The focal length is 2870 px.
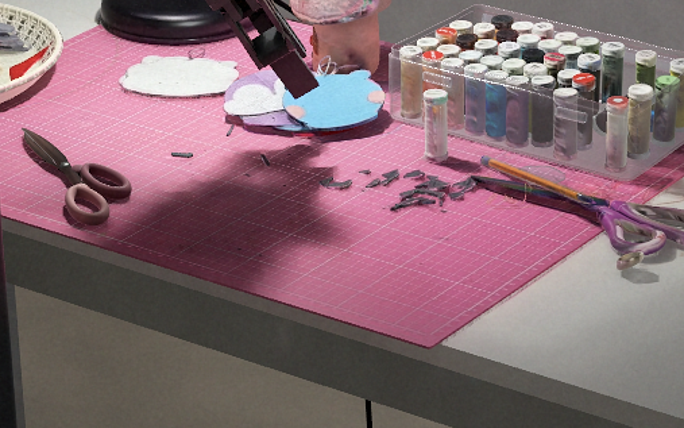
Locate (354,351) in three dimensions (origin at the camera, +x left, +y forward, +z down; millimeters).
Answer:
(-11, 2543, 122)

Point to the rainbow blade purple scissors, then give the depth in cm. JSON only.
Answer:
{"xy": [633, 214], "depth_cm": 216.4}

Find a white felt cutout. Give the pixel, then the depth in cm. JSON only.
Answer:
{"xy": [149, 77], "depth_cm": 244.9}

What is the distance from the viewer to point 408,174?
7.416 ft

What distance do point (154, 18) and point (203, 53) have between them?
0.062 meters

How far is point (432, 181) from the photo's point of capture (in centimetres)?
224.4

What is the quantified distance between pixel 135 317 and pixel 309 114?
0.432 meters

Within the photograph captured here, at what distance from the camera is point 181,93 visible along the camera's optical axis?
7.925ft

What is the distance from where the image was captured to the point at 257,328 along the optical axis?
2605 millimetres

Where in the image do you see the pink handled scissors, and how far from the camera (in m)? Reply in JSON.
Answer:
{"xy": [82, 185], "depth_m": 2.232}

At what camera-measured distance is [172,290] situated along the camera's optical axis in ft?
8.707

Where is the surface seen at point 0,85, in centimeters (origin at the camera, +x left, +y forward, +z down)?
(28.3, 238.4, -10.6)

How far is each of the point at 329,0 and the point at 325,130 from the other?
4.83 inches

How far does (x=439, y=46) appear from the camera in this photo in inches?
92.86

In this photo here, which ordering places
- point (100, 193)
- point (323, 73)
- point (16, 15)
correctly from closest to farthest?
point (100, 193) → point (323, 73) → point (16, 15)

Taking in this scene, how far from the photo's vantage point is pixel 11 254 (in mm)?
2769

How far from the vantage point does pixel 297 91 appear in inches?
89.20

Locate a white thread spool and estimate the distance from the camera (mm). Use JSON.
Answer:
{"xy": [437, 147], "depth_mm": 2279}

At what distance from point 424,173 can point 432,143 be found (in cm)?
3.4

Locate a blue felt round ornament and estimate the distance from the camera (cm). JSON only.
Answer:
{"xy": [352, 100], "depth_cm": 235.6}

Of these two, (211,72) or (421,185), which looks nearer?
(421,185)

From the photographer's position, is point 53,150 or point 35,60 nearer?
point 53,150
